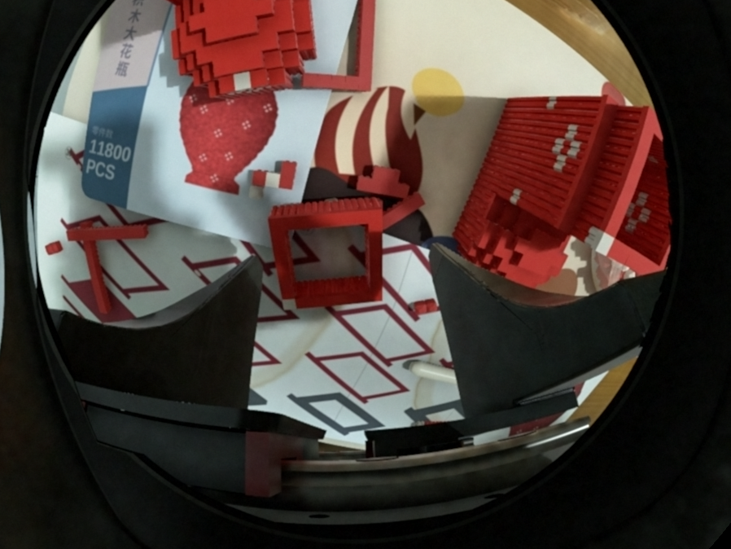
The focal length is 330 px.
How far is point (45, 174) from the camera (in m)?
0.162
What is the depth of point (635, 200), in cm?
11.8
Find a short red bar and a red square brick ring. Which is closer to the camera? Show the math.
Short red bar: at (399, 210), depth ≈ 17.8 cm
Red square brick ring: at (342, 214), depth ≈ 15.8 cm
Compare the depths: 15.8 < 17.8
Closer to the camera: red square brick ring
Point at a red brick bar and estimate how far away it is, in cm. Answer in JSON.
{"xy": [102, 291], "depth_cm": 18.6}
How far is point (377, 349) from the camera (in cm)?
21.5
